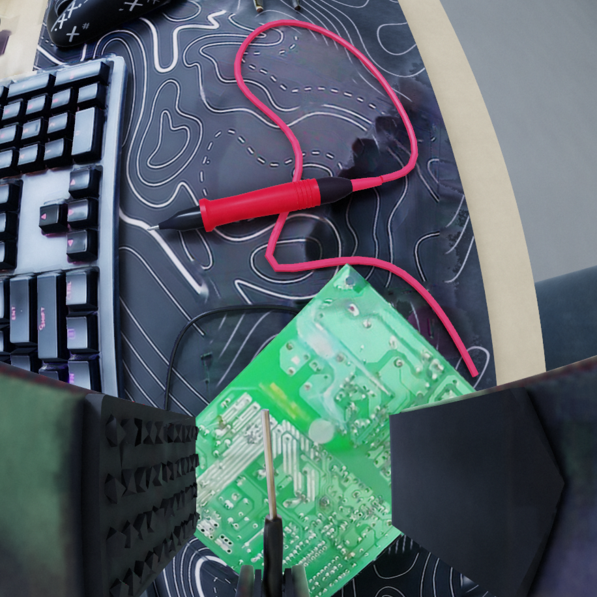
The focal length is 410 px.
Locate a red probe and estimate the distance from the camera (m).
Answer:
(305, 189), 0.224 m

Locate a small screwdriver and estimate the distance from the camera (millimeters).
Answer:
(275, 530), 103 millimeters

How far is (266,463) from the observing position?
10.3 centimetres

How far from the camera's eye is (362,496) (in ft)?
0.568

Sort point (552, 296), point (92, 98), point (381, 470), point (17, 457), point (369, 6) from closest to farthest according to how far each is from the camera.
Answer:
point (17, 457) → point (381, 470) → point (92, 98) → point (369, 6) → point (552, 296)

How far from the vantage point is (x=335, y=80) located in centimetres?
25.2

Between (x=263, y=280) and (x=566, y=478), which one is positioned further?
(x=263, y=280)

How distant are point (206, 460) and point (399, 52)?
29.5 centimetres

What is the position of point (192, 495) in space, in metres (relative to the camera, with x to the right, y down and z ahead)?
(-0.020, 0.037, 0.069)

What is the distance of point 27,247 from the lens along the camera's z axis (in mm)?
208

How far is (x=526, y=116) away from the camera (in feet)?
3.647

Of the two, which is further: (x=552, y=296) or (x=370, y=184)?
(x=552, y=296)

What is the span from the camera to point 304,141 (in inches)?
9.64

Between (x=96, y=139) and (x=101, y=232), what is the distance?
0.193ft

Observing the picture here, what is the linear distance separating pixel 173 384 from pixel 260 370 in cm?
6.9

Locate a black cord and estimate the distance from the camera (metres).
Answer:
(167,388), 0.217 metres

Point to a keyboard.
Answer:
[29, 141]

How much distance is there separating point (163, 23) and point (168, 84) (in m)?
0.064

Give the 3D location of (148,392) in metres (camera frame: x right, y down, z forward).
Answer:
(-0.086, 0.054, 0.220)

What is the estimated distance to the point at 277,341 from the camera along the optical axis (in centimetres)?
18.5

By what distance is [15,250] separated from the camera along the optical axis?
0.206m
